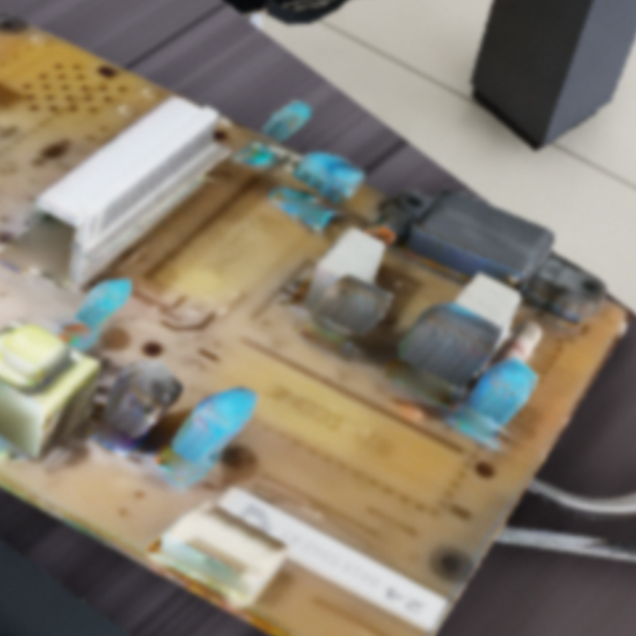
Give me the depth of the power supply board at (244, 325). Measure in centimetres. Leave out the unit. 30.4
How far from pixel (51, 133) is the power supply board at (244, 325)? Measure in centimetres. Leave out the unit. 6.7
Quick one: depth of pixel (531, 566)? Measure in centimetres. Leave out the unit. 30.7
How far do you reckon pixel (531, 566) is from pixel (378, 444)? Measure in centimetres. Leave out the unit. 4.4
depth check: pixel (125, 502) beyond pixel (444, 40)? (yes/no) No
Determine the distance from pixel (529, 17) to pixel (568, 201). Measure in centimetres. Leave out the unit. 10.1
What depth would a depth sensor at the camera report for pixel (51, 133)? Measure in centimetres. Leave out the unit. 33.8
